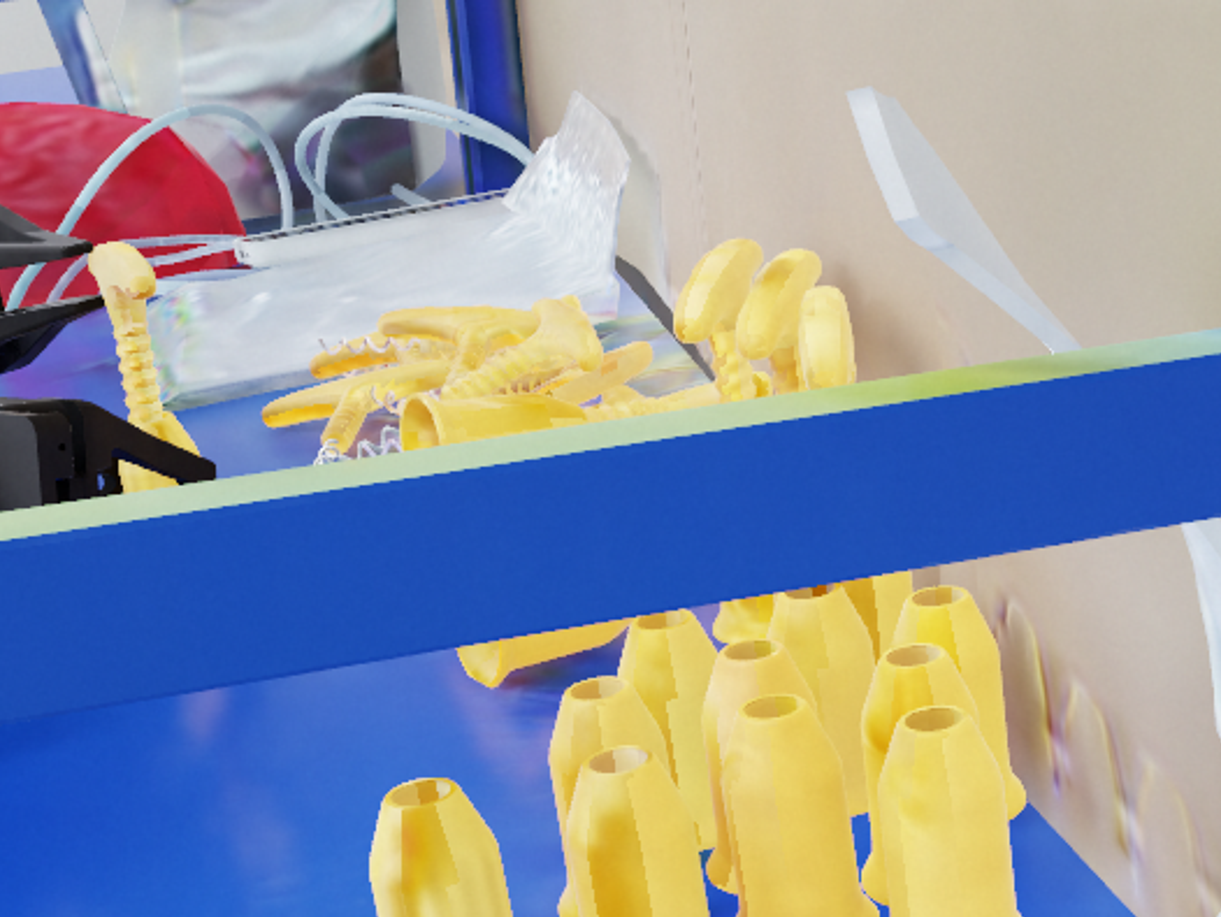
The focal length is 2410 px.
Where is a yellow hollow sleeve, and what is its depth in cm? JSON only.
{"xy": [802, 862], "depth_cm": 51.1}
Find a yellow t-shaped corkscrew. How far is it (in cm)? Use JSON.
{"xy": [110, 263], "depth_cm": 76.0}
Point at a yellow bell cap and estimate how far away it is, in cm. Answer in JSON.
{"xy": [460, 869], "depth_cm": 48.4}
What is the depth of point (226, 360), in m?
1.056
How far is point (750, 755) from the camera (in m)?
0.506
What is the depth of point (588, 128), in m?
1.165
